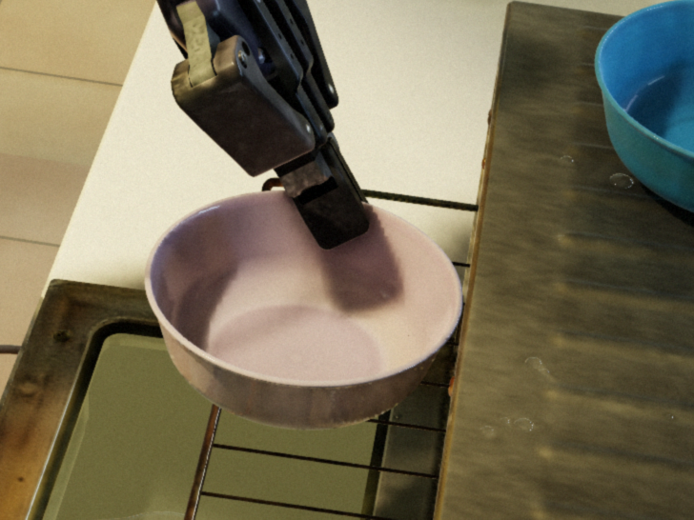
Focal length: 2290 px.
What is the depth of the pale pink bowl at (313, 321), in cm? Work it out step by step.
Real size: about 11.2 cm
Edges: (145, 290), (453, 332)
Size in the image = sqrt((453 - 145)^2 + (332 - 290)^2) = 311 px
Depth = focal length * real size / size in the image = 2290 * 11.2 / 311 = 82.5 cm
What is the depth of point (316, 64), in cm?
90.0
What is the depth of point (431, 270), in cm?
86.6
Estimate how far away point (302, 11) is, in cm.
90.8
